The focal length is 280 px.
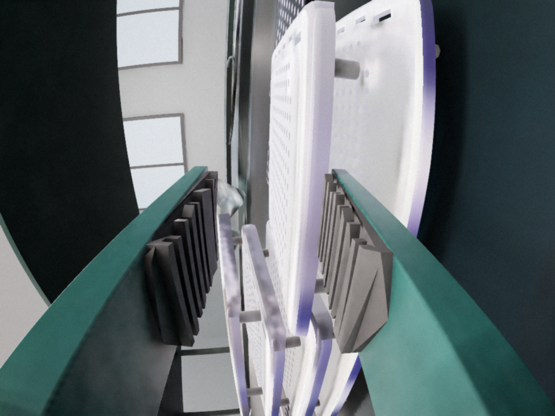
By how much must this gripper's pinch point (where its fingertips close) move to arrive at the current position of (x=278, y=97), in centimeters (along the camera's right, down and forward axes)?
(0.3, -5.3, 4.6)

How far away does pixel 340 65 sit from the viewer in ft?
0.236

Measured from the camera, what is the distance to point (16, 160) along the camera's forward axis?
42.6 centimetres

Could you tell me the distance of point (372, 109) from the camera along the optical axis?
9.0 centimetres

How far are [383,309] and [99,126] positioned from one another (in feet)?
3.971

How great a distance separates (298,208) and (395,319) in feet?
0.169

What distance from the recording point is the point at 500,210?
6.2 centimetres

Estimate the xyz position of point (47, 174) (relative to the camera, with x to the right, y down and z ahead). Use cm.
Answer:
(-62.9, -9.3, 57.1)

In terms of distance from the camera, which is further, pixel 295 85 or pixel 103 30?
pixel 103 30

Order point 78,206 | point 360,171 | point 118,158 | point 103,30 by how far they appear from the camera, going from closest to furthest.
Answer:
point 360,171, point 78,206, point 103,30, point 118,158

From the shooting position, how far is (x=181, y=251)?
0.043 metres

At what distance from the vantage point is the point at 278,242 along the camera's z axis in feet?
0.458

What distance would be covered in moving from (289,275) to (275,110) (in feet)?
0.286

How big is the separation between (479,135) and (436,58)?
0.111 ft

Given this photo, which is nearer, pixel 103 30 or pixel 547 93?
pixel 547 93

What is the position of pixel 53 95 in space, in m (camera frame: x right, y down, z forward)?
(-0.642, -0.325, 0.565)

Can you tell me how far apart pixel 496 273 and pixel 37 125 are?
0.849 meters

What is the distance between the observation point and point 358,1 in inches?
4.66

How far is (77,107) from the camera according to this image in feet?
2.383

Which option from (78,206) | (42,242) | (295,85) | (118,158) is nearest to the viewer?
(295,85)

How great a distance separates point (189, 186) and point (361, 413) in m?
0.179

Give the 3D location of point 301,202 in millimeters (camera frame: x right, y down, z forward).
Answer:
(7, -2, 77)

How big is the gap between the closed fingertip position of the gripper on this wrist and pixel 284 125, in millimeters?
42

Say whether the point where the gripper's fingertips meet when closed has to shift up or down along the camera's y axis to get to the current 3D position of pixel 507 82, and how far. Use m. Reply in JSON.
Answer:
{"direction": "up", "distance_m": 0.035}

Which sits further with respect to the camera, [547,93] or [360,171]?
[360,171]

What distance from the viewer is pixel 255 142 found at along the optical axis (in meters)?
0.501

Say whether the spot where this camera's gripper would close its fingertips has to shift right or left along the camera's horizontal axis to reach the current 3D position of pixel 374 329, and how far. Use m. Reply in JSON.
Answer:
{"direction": "right", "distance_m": 0.018}
